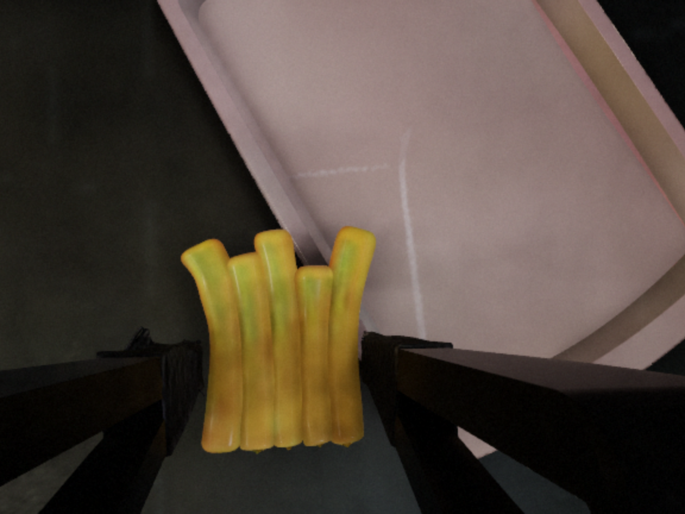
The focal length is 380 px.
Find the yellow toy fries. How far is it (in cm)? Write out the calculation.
Pixel: (282, 332)
Opposite edges: (277, 229), (291, 446)
Span in the image = √((291 − 277)² + (446 − 229)²) = 217 px
Real span ≈ 5.6 cm
Depth = focal length × real span ÷ span in the image = 380 × 5.6 ÷ 217 = 9.8 cm
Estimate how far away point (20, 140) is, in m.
0.149
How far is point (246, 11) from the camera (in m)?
0.154
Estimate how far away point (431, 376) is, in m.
0.067
